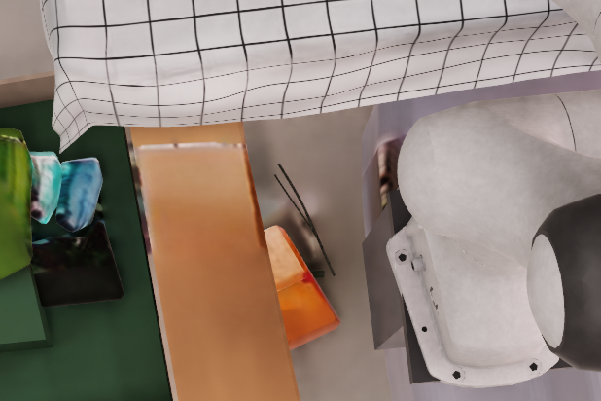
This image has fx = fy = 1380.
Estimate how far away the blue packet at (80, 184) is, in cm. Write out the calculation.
Real size: about 9.0 cm
Edges: (75, 231), (83, 158)
Size in pixels = sqrt((83 - 75)^2 + (231 - 158)^2) = 73 px
Depth = focal length * real size / size in pixels = 1380 * 9.0 / 73 = 170.1 cm
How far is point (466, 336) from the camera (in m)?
1.362
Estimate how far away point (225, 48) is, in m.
1.490
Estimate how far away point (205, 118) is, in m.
1.600
